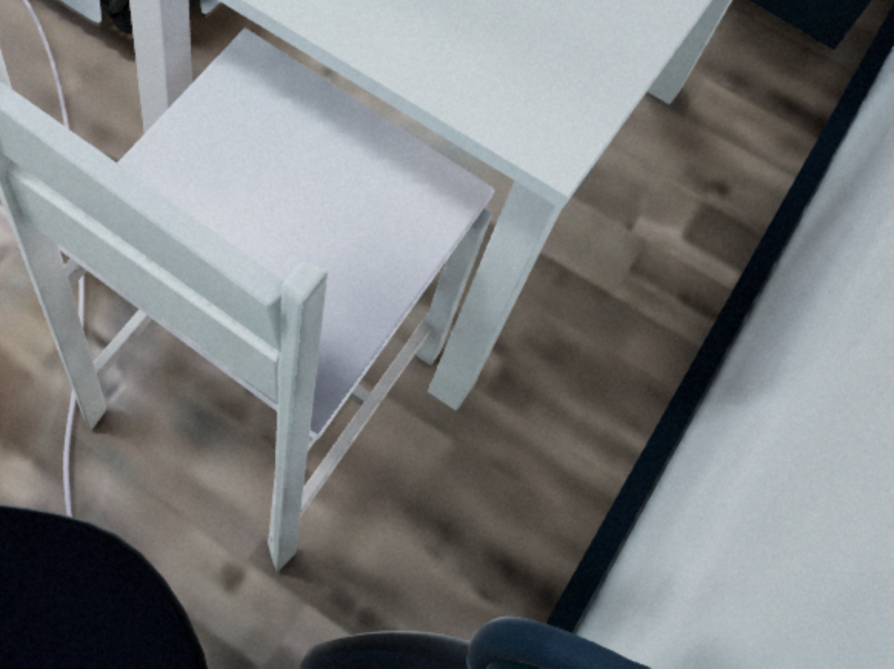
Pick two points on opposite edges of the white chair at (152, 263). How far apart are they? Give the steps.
Physical size ≈ 50.2 cm
Opposite edges: (69, 379), (298, 61)
Size in pixels = √((298 − 69)² + (379 − 61)²) = 392 px
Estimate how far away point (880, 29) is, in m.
2.063
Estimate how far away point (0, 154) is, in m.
1.037
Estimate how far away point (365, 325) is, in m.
1.294
